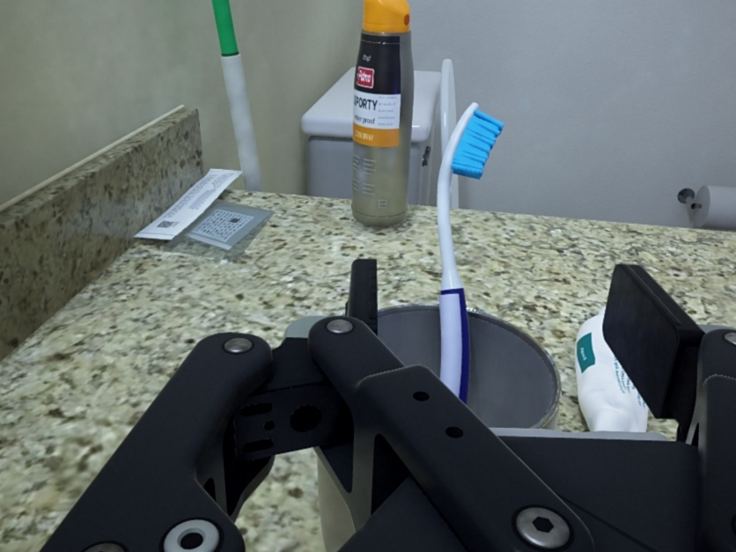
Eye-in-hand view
The camera sees the bottle at <385, 72> at a depth of 20.2 inches.
The camera sees the spot at <662, 544> at a depth of 3.1 inches.
The camera sees the translucent bag at <224, 223> at a depth of 22.2 inches.
The camera sees the toothbrush at <467, 151> at a depth of 9.7 inches.
The camera sees the spot at <473, 305> at a depth of 18.3 inches.
The camera sees the spot at <607, 504> at a depth of 3.3 inches.
From where the picture was taken, the spot at <14, 368> is about 15.1 inches away.
The estimated depth of the spot at <486, 326> from the camera is 9.9 inches.
